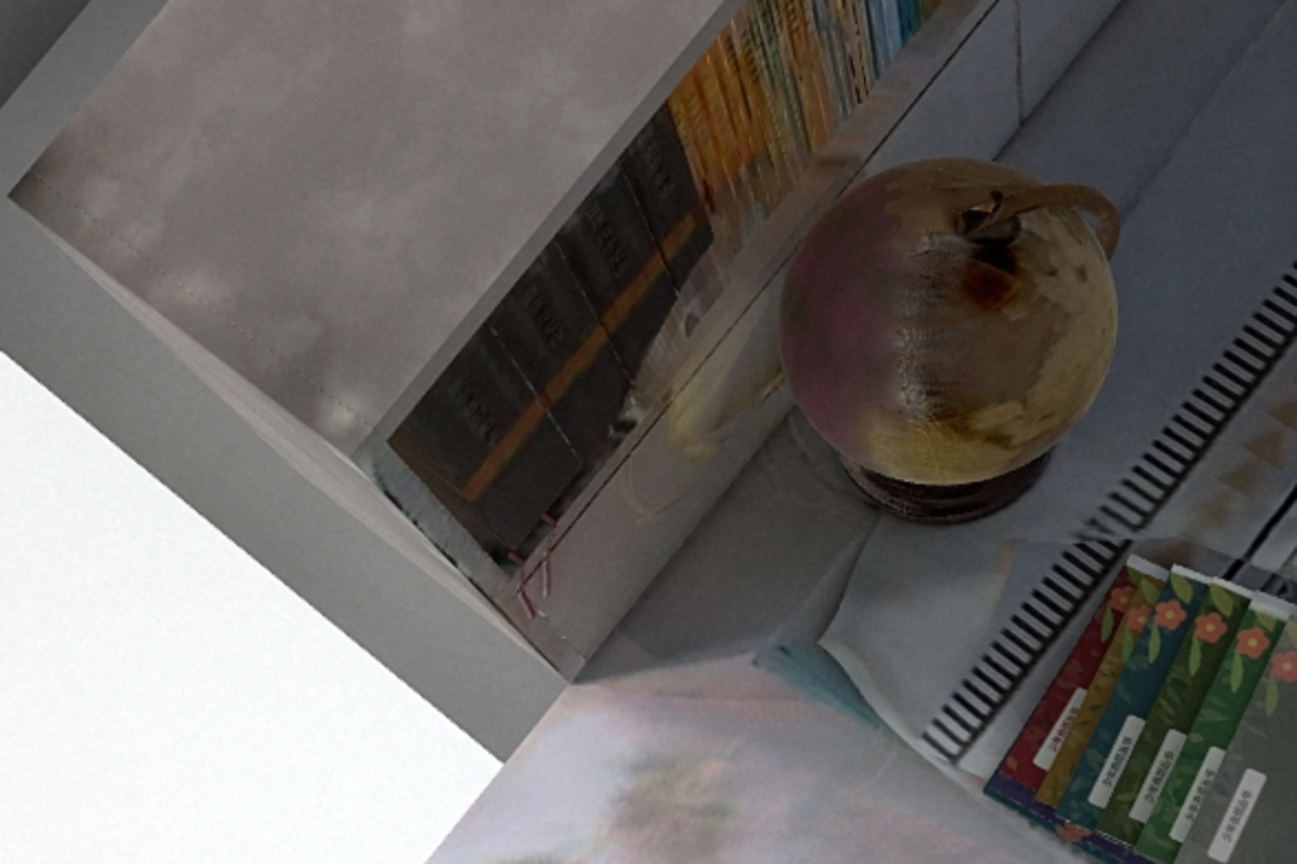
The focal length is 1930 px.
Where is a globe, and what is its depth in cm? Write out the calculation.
Location: (997, 279)
Edges: (780, 295), (1104, 379)
Apparent size = √((1104 − 780)² + (379 − 295)²) = 335 px
True size ≈ 18.9 cm
Depth = focal length × true size / apparent size = 1930 × 18.9 / 335 = 108.9 cm
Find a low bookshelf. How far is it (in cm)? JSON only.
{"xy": [732, 387], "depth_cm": 125.1}
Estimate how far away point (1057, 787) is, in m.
1.187
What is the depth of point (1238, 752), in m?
1.135
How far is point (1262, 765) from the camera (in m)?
1.129
